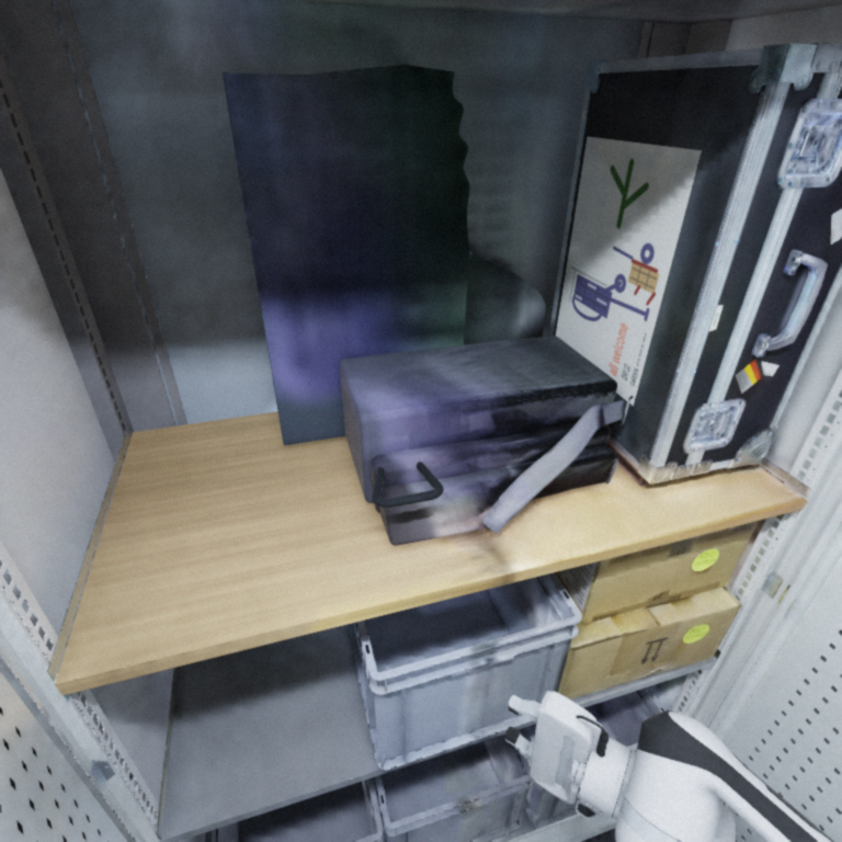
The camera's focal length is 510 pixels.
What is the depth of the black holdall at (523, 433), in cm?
93.1
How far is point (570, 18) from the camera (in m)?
0.973
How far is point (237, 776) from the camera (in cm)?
100.0
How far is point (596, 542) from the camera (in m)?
0.851
